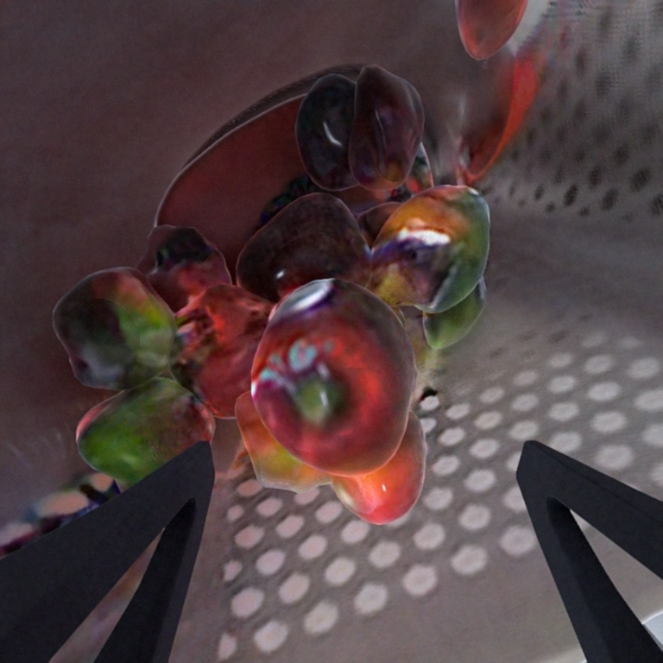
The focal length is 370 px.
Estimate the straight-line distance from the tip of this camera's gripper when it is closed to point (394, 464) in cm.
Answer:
5.3

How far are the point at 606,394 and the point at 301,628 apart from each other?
214 mm

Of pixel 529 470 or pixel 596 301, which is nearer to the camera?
pixel 529 470

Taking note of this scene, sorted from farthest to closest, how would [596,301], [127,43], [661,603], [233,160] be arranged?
[233,160] → [596,301] → [127,43] → [661,603]

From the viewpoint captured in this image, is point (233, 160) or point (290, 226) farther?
point (233, 160)

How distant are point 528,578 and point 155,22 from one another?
1.031 feet

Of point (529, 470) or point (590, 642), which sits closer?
point (590, 642)

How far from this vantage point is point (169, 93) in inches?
9.70

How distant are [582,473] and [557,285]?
267 mm

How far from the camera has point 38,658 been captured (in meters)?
0.046

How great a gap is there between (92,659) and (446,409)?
23.1 centimetres

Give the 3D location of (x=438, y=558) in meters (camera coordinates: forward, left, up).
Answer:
(0.187, -0.055, -0.116)

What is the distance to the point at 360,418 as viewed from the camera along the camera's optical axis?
0.403 feet

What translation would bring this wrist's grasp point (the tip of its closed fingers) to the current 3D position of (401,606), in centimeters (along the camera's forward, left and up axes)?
(6.9, -2.4, -9.5)

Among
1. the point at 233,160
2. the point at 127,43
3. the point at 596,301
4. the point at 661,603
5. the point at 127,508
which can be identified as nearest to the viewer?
the point at 127,508

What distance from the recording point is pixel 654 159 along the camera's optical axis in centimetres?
23.1

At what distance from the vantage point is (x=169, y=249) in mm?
248

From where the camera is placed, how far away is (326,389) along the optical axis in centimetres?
12.1

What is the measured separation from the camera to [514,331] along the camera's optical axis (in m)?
0.296

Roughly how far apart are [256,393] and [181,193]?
218mm

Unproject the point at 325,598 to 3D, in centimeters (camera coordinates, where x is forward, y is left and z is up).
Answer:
(18.9, 0.3, -13.8)

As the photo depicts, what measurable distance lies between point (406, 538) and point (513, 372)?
14.0 centimetres

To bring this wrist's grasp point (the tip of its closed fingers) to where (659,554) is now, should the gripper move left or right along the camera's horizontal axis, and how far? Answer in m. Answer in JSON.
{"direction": "right", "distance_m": 0.046}

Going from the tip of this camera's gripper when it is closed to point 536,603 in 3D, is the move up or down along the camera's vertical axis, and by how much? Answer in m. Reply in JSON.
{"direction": "down", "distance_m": 0.081}

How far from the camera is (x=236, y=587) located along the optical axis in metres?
0.205

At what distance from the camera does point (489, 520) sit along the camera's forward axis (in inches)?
7.57

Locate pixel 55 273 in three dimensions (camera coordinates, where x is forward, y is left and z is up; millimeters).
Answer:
(231, 175, 37)
